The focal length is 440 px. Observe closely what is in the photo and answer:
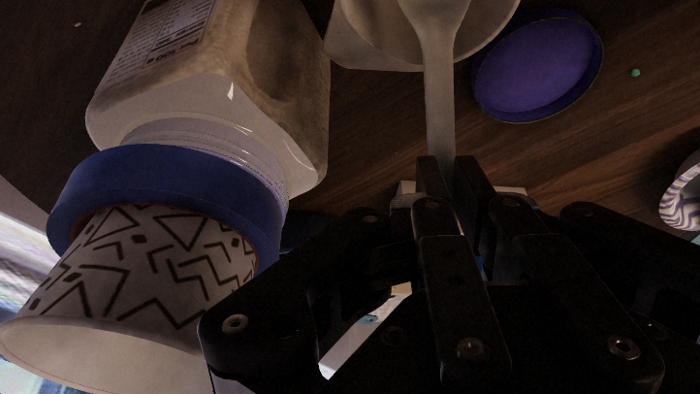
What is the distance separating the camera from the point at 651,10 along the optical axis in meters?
0.30

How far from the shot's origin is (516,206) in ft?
0.40

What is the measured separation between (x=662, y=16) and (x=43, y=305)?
39.2 centimetres

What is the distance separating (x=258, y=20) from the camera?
254mm

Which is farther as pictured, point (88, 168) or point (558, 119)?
point (558, 119)

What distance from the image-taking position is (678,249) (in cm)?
10.2

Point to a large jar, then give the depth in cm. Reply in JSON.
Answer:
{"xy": [228, 91], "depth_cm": 19.7}

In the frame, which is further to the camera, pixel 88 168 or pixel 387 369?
pixel 88 168

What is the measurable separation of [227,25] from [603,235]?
7.26 inches

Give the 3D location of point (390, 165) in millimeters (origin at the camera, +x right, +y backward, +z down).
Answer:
(39, -422, -31)

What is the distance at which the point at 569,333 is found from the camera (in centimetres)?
7.9

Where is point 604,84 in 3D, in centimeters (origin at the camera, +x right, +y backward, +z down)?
(20.7, -34.8, -9.1)

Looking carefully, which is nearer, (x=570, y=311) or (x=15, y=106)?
(x=570, y=311)

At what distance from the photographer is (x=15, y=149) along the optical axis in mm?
400

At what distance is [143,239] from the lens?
0.17 meters

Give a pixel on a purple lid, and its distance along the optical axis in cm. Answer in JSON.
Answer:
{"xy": [533, 59], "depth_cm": 32.5}

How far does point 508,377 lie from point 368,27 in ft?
0.60

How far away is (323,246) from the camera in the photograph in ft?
0.36

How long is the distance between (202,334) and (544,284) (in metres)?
0.07
